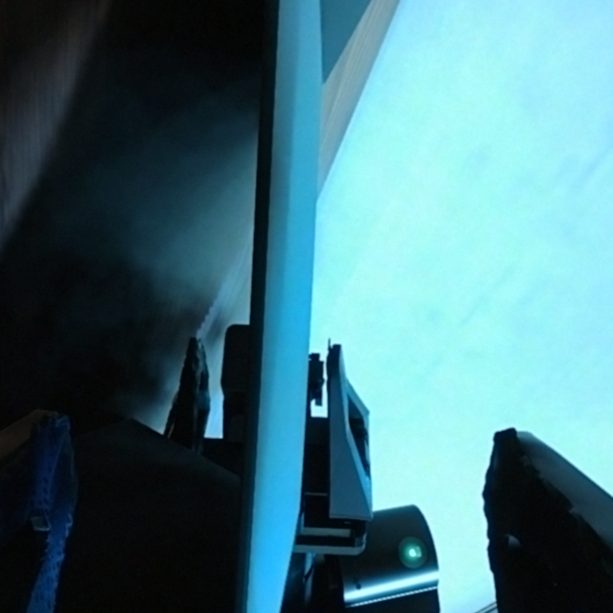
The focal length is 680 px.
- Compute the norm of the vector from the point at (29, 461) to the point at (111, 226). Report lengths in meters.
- Just about 0.10 m.
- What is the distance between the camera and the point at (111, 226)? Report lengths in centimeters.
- Close to 17 cm.
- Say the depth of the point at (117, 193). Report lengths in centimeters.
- 16 cm.
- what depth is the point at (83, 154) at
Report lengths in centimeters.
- About 14 cm from the camera.
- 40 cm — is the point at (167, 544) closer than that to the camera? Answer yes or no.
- Yes.
